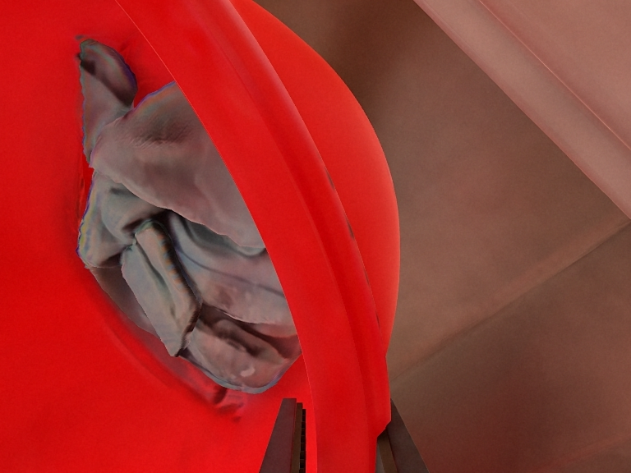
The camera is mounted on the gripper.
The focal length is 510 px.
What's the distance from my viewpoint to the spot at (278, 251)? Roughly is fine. The distance from the camera to the spot at (278, 251) is 13 centimeters.
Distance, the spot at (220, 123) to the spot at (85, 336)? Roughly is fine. In the real scene, the spot at (220, 123) and the spot at (85, 336) are separated by 32 centimeters, point to point.
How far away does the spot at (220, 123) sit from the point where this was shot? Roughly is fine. The z-distance from the camera to the spot at (220, 123) is 12 centimeters.
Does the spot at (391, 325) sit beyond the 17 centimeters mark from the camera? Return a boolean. true
